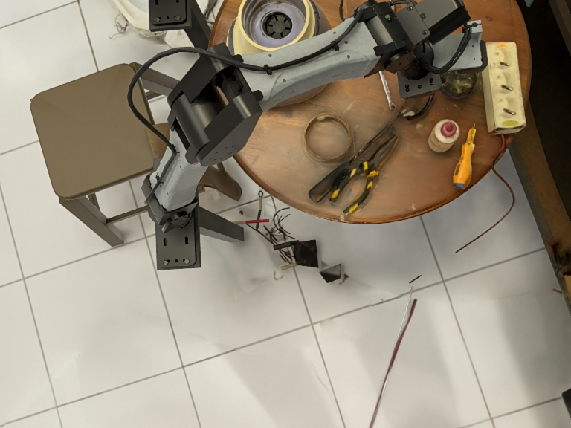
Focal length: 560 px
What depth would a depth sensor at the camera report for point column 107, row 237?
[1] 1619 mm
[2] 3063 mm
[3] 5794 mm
1
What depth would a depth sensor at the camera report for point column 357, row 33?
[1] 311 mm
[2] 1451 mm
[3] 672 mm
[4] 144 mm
3
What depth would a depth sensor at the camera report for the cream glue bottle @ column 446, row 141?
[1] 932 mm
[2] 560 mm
1
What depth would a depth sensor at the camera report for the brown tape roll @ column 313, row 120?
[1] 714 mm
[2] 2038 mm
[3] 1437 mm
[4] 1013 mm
4
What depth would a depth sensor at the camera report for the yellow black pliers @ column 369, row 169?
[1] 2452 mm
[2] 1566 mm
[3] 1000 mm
3
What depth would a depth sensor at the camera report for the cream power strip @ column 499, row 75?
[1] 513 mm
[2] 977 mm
2
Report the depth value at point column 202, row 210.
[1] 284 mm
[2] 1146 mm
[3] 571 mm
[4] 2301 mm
2
